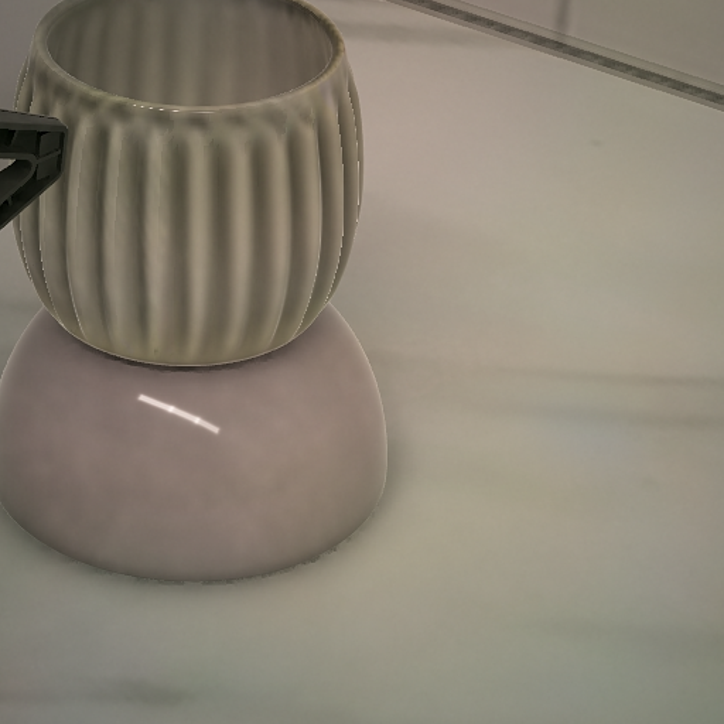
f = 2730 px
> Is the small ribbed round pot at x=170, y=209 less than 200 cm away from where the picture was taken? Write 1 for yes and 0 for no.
1
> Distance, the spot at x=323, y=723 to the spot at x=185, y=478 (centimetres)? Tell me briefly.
Close to 7.8 cm.
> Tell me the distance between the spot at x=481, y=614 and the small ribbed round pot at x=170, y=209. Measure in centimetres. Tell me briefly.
Approximately 14.1 cm.
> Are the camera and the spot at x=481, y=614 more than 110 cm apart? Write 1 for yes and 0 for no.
0
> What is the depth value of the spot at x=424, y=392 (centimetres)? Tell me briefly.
Maybe 82.7 cm.
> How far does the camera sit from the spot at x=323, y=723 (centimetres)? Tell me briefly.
69.5 cm from the camera.
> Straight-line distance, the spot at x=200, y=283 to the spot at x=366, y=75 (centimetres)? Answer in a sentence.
I get 31.7 cm.
